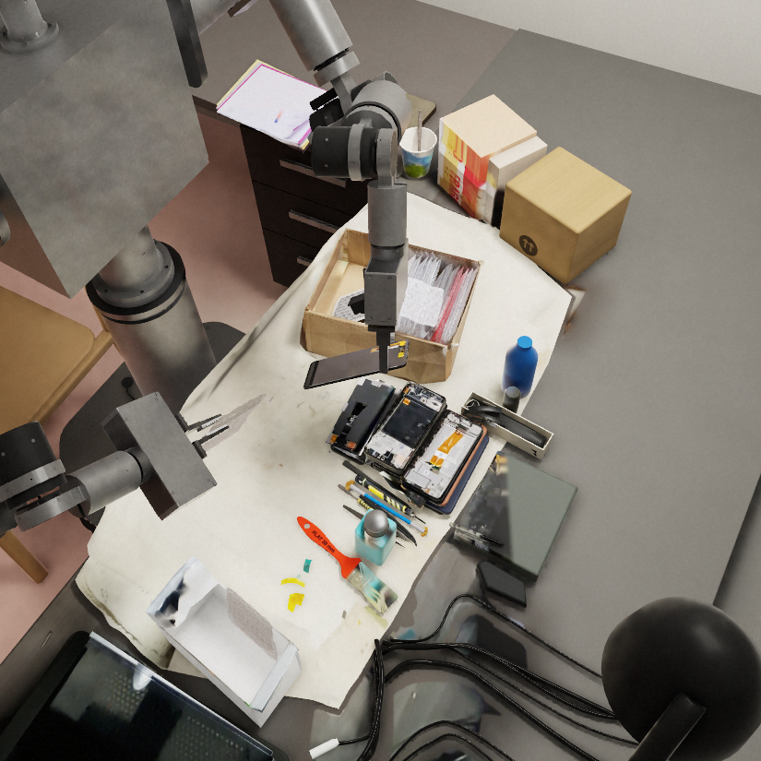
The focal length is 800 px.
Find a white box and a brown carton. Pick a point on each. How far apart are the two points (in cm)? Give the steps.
White box: at (231, 659), depth: about 115.2 cm
Brown carton: at (552, 219), depth: about 142.8 cm
Offset in the image plane: about 86.4 cm
Depth offset = 142.8 - 115.2 = 27.6 cm
Distance = sqrt(offset in the image plane^2 + depth offset^2) = sqrt(86.4^2 + 27.6^2) = 90.7 cm
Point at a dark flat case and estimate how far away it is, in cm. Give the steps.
Location: (503, 505)
Edges: (493, 560), (539, 468)
Size in pixels = sqrt((539 - 493)^2 + (560 - 468)^2) = 103 px
Real size: about 16.5 cm
Distance = focal length * real size / size in pixels = 800 * 16.5 / 103 = 128.2 cm
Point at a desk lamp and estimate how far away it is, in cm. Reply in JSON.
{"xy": [699, 655], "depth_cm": 52.3}
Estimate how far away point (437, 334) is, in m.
1.360
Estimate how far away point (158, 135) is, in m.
1.126
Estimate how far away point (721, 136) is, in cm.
171.9
